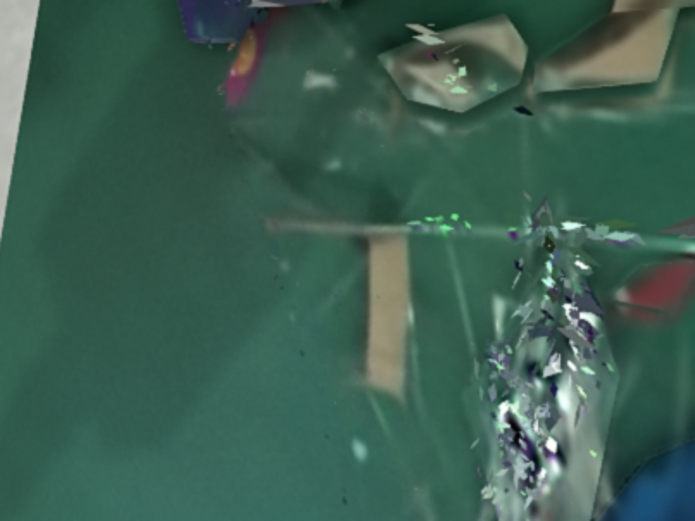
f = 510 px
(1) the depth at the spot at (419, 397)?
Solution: ~10.4 inches.
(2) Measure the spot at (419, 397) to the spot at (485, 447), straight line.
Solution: ~1.2 inches.
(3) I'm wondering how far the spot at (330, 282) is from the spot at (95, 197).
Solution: ~5.6 inches.
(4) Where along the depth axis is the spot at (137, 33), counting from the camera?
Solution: ~9.7 inches.
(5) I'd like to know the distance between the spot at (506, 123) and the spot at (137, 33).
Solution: ~7.2 inches.
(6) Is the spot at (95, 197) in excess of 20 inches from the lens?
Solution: Nope.
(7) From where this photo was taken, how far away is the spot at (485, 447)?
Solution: ~10.2 inches.
